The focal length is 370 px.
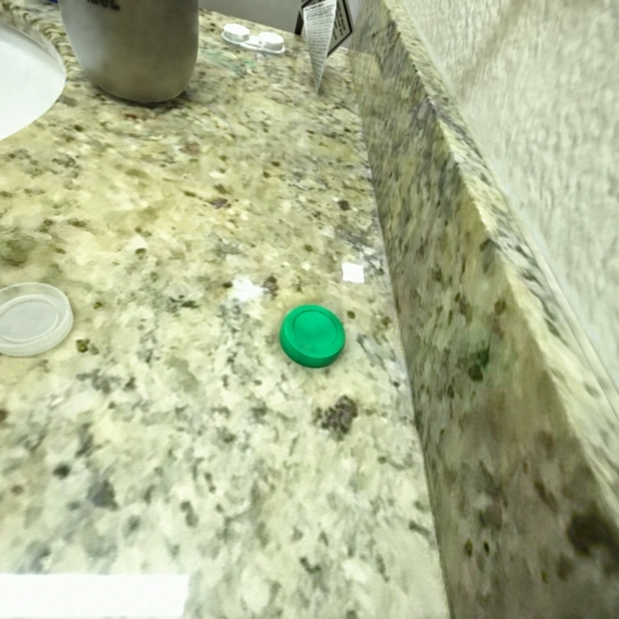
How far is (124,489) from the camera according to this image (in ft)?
0.419

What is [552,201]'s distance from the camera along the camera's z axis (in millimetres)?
133

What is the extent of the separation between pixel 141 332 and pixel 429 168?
0.524 ft

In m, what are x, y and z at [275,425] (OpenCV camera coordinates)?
(-0.014, 0.047, 0.153)

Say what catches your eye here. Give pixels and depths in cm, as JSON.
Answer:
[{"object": "printed tag", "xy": [332, 17], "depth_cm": 32.2}]

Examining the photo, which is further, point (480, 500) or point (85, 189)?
point (85, 189)

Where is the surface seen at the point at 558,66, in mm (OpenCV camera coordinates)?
(93, -91, 140)

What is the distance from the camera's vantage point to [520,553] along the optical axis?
0.103 metres

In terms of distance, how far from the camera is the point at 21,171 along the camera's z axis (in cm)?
20.6

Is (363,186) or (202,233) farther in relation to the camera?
(363,186)

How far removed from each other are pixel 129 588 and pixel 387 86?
0.319 m

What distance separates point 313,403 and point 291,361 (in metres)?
0.022

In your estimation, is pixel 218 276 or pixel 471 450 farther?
pixel 218 276

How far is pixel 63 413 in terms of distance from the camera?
0.137m

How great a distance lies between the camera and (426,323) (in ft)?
0.561

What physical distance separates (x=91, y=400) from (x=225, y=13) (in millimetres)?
2058

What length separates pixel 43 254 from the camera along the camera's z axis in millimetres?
177

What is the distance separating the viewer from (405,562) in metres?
0.134
